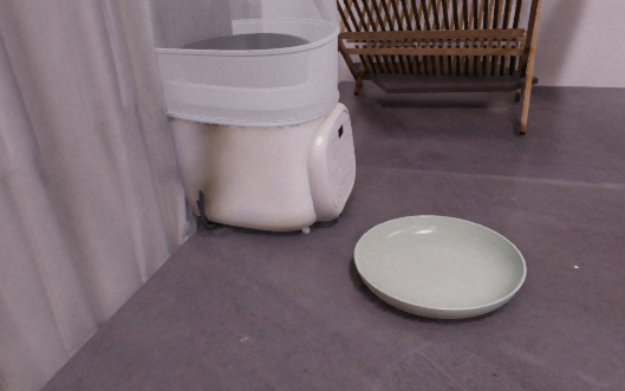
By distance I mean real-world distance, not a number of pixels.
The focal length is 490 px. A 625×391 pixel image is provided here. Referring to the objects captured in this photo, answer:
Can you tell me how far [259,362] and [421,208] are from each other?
379mm

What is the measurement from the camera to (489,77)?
1.193 metres

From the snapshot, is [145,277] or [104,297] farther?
[145,277]

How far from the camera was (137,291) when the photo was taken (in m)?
0.608

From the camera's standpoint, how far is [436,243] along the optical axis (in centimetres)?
66.8

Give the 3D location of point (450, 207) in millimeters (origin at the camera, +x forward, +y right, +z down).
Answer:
(765, 212, 18)

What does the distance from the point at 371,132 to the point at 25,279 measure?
770 millimetres

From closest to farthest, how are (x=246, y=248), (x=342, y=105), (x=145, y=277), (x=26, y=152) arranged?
(x=26, y=152) → (x=145, y=277) → (x=246, y=248) → (x=342, y=105)

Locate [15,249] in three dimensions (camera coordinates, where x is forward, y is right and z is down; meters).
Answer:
(0.437, -0.269, 0.049)

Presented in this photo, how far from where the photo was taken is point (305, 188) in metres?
0.666

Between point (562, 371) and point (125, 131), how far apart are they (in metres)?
0.524

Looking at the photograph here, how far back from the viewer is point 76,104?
19.28 inches

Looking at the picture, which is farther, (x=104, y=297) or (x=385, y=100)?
(x=385, y=100)

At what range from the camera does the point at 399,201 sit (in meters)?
0.789

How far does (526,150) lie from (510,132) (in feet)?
0.319

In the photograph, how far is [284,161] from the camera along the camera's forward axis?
25.12 inches

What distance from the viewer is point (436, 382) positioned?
1.527 ft
